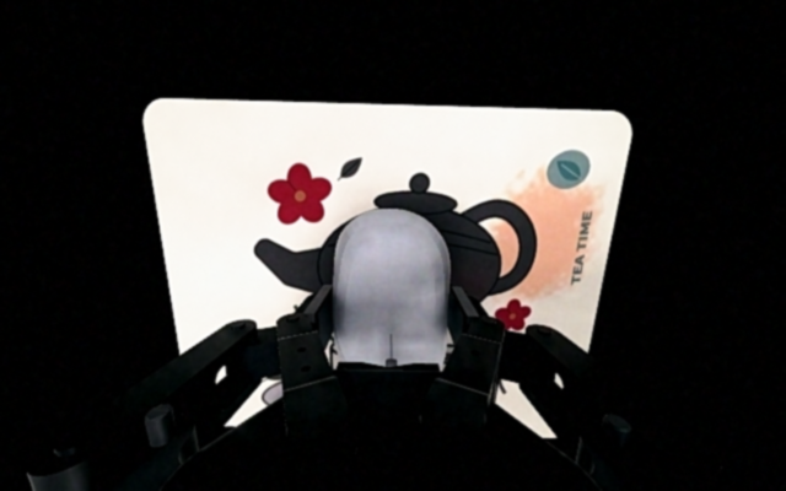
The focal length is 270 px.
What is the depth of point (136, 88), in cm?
14.6
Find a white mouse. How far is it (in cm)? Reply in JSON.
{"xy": [392, 298], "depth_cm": 12.5}
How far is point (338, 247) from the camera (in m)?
0.133
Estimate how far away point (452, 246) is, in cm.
16.1
